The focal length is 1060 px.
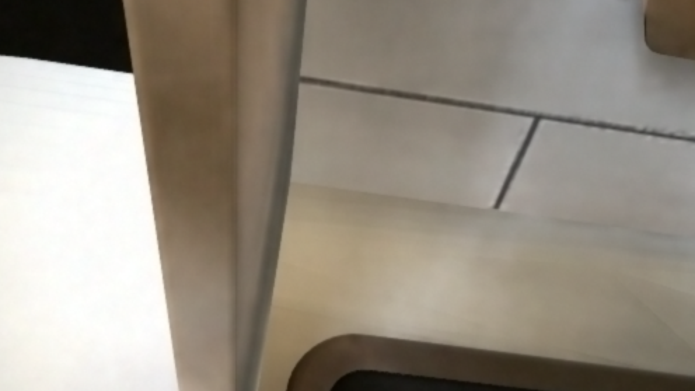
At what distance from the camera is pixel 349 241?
0.229 meters

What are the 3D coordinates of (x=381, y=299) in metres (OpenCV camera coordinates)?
(0.007, 0.022, 0.223)

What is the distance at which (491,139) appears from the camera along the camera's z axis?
214mm

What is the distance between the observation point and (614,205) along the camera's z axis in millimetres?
230

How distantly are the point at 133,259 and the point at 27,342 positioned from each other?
26 mm

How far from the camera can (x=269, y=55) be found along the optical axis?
0.343 ft

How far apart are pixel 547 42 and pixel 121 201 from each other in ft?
0.320

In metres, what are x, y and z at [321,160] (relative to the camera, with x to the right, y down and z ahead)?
(-0.005, -0.007, 0.227)

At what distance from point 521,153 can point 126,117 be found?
8.8 centimetres

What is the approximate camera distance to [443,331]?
0.220 metres

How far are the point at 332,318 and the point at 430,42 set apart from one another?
0.207ft

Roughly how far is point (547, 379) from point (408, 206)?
4.9cm

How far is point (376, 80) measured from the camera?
0.201 m

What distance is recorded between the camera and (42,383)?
20.8cm

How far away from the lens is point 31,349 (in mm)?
211

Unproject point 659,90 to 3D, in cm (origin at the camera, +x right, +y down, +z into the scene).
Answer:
(5.8, -2.0, 19.4)

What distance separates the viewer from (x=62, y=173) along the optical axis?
23.1 cm
